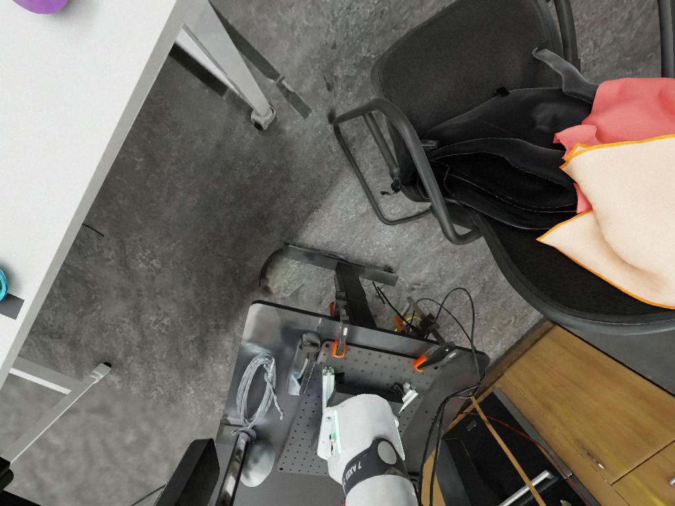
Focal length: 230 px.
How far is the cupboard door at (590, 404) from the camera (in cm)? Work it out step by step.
Physical span ~ 45.0 cm
Edge pixels: (561, 433), (628, 369)
Span in pixels = sqrt((628 - 561)**2 + (433 - 369)**2) = 93 px
Depth = focal length * physical span / span in pixels = 230 * 45.0 / 93 = 111.3 cm
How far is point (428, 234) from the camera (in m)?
1.265
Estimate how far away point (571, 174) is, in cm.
36.4
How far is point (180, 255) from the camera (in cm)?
117.2
